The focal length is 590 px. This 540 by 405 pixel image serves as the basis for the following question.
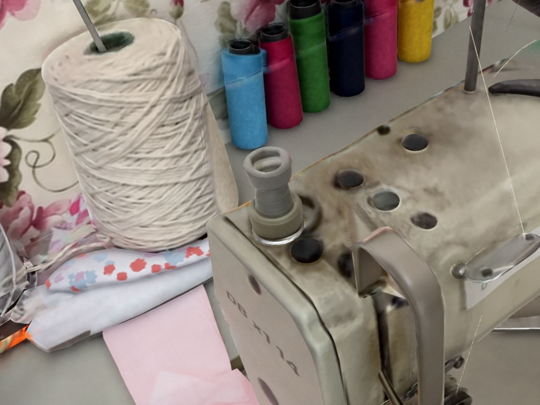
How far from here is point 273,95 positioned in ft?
1.998

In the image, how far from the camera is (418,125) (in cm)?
25.5

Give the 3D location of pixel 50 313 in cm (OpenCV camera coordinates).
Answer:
(-17.2, 8.8, 46.5)

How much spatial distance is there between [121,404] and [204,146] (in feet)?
0.662

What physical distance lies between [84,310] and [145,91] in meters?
0.180

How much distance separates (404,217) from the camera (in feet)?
0.702

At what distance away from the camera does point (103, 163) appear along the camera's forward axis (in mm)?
445

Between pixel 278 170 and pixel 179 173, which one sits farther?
pixel 179 173

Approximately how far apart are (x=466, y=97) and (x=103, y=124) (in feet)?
0.859

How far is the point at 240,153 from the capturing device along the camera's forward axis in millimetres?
616

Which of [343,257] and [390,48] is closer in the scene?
[343,257]

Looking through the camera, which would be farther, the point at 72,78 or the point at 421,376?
the point at 72,78

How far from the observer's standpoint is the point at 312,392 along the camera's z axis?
0.212 meters

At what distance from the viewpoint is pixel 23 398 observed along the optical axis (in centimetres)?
43.3

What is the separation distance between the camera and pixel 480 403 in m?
0.387

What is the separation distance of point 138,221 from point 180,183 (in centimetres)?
4.7

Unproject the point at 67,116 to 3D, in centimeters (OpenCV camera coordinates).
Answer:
(-14.8, -6.3, 43.3)
